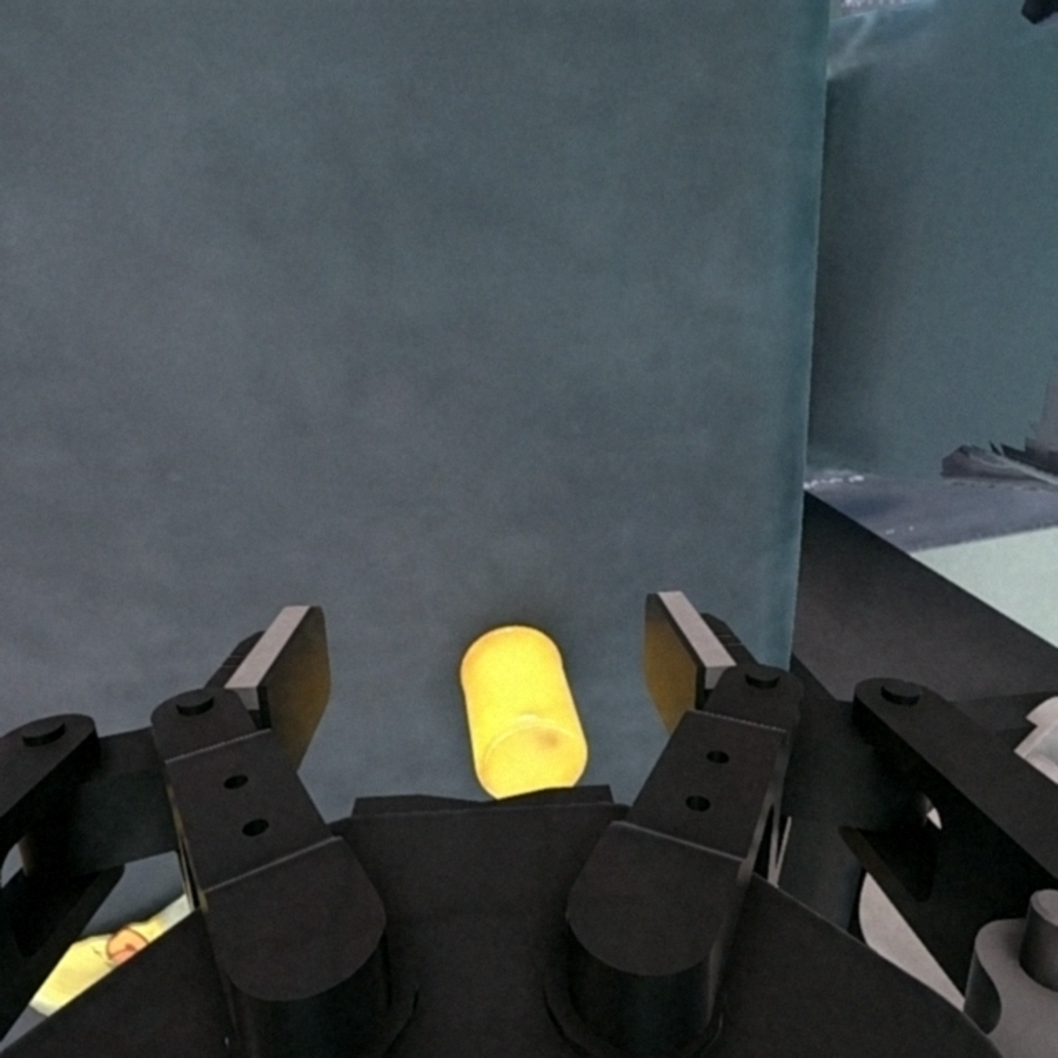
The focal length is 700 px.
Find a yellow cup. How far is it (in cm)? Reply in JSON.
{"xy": [515, 741], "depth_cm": 20.8}
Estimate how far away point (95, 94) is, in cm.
17.8
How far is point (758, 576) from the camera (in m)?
0.26
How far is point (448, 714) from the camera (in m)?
0.26
